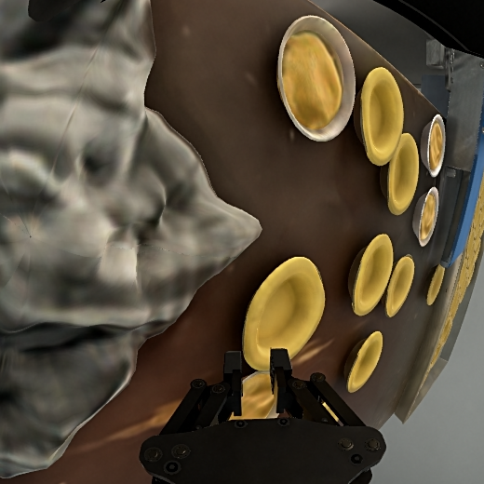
Is my end effector aligned on the pastry shell near column 297, row 281 inside 20 mm?
[A] Yes
[B] No
B

Looking through the gripper camera, what's the vertical distance between the gripper's aim line and the filled white cup near column 323, row 100?
[A] 131 mm up
[B] 131 mm down
A

Shift the hand to face the spot at pixel column 442, row 208: how much over and up or down?
[A] 311 mm to the right and 8 mm up
[B] 311 mm to the left and 8 mm up
A

Tell me how the hand must move, in its own frame, to be at the filled tart mold near column 431, row 152.
[A] 208 mm to the right, 99 mm down and 201 mm forward
[B] 208 mm to the left, 99 mm up and 201 mm forward
[C] 208 mm to the right, 99 mm up and 201 mm forward
[D] 208 mm to the left, 99 mm down and 201 mm forward
C

Please say distance from gripper finger tip until the spot at pixel column 251, row 48.
[A] 239 mm
[B] 161 mm
B

Estimate the left/right move needed to align the gripper with the filled white cup near column 323, row 100.
[A] 41 mm to the right
[B] 41 mm to the left
A

need to line the fingers up with the spot at pixel column 227, row 176, which way, left or right?
[A] right
[B] left
B

